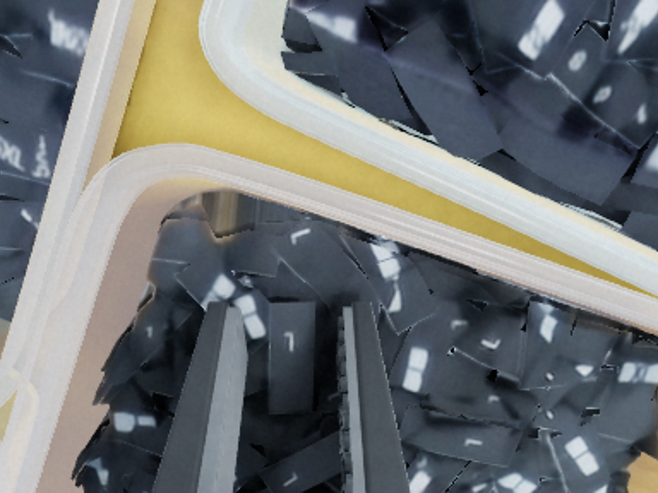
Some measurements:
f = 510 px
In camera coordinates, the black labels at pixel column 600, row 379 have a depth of one hundred thirty-seven millimetres.
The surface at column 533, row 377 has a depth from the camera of one hundred thirty-four millimetres.
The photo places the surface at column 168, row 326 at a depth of one hundred twenty-seven millimetres.
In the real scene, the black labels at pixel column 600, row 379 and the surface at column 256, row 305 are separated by ninety-two millimetres, point to point.
